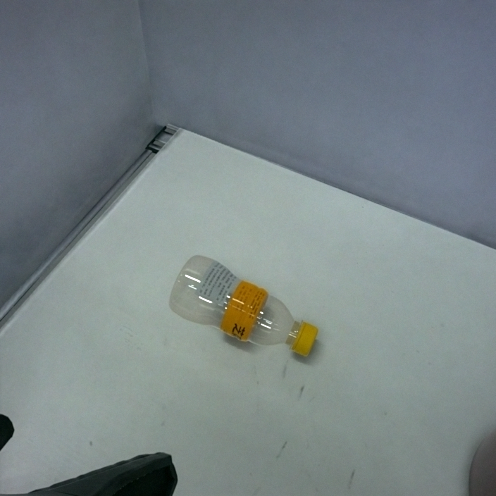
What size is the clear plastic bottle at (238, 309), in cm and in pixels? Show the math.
True size ≈ 13.3 cm
Edge pixels: (176, 278), (299, 339)
Size in the image = √((299 - 176)² + (339 - 278)²) = 137 px
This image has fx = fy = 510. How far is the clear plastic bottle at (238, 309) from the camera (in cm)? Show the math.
Depth = focal length × true size / size in the image = 510 × 13.3 / 137 = 49.5 cm
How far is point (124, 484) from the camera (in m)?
0.156
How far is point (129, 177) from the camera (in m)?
0.678
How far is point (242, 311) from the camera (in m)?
0.484
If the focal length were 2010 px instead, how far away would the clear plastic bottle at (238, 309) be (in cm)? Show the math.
Depth = focal length × true size / size in the image = 2010 × 13.3 / 137 = 195.1 cm
